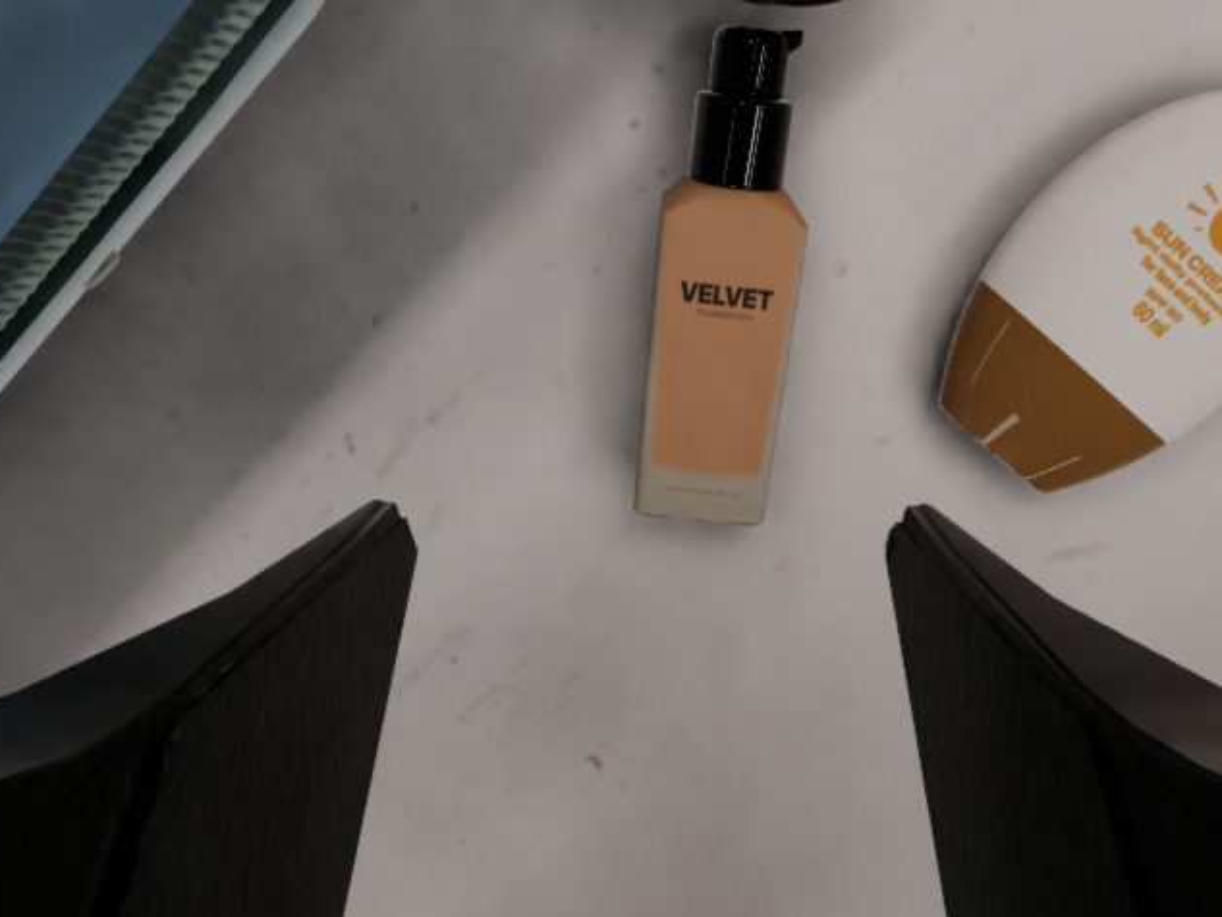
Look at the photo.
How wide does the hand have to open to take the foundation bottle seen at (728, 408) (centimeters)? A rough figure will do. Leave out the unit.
3

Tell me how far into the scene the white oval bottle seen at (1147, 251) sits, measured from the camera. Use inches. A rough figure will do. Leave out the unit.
9

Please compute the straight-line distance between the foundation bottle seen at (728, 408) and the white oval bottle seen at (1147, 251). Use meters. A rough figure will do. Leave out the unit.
0.09

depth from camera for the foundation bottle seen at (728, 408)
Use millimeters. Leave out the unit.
235

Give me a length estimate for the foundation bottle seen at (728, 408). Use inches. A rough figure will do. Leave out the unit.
3

